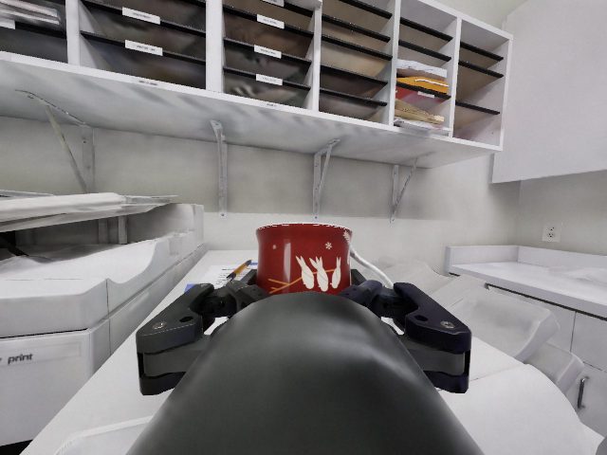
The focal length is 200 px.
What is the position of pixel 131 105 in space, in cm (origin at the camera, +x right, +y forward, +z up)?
(-44.1, 50.2, 31.2)

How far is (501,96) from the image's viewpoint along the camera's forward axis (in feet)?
2.40

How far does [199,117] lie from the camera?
0.55m

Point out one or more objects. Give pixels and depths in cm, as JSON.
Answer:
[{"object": "envelope", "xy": [421, 82], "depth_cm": 62.3}]

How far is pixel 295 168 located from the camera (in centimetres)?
84.3

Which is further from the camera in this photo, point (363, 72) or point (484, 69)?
point (484, 69)

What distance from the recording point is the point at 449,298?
343 mm

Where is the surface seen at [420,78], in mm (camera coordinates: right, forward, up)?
(371, 621, 473)

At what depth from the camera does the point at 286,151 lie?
0.82m

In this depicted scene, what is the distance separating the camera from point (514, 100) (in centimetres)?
104.4

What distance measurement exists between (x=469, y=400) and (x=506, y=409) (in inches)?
1.01

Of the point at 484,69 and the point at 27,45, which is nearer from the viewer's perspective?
the point at 27,45

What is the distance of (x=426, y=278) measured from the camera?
0.43m

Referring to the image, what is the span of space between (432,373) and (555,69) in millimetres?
1594

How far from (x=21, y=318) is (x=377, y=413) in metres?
0.27

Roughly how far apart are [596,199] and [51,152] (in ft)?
7.55

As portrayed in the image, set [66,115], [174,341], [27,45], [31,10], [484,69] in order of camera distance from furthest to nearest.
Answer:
[484,69], [66,115], [27,45], [31,10], [174,341]

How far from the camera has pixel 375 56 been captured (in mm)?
576
